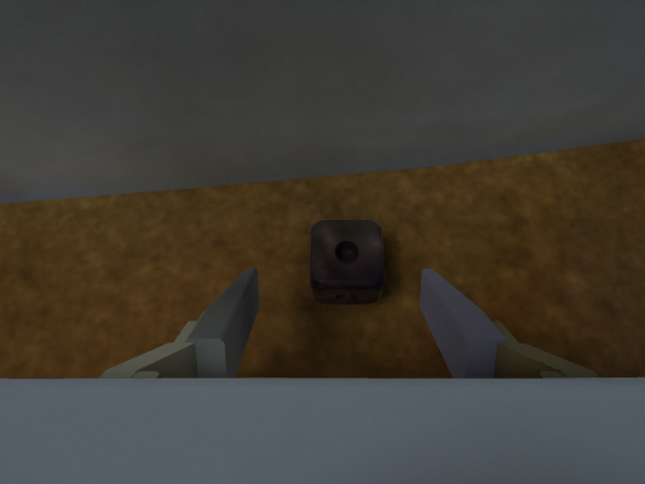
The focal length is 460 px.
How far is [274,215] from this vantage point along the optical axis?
26.7 cm

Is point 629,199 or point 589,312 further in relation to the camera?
point 629,199

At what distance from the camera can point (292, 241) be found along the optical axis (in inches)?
10.25

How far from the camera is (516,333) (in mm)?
238

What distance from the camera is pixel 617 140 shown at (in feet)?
0.909

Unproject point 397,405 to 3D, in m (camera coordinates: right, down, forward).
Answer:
(0.014, 0.031, 0.085)

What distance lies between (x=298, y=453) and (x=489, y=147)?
231mm

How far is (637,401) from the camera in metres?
0.086

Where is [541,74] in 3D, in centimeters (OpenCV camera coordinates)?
(9.8, -7.5, 20.4)

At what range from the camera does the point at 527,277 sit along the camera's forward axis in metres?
0.249

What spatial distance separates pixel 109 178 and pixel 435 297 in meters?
0.192

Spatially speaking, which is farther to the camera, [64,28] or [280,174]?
[280,174]

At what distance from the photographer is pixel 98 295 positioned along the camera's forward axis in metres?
0.252

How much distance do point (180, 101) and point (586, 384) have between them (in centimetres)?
17.9

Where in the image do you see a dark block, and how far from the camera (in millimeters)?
(346, 257), 228 millimeters

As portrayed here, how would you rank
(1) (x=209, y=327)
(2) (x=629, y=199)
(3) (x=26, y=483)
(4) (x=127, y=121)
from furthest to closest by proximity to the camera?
(2) (x=629, y=199) → (4) (x=127, y=121) → (1) (x=209, y=327) → (3) (x=26, y=483)

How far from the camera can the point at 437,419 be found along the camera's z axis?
0.081 m

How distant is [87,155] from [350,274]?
0.146 m
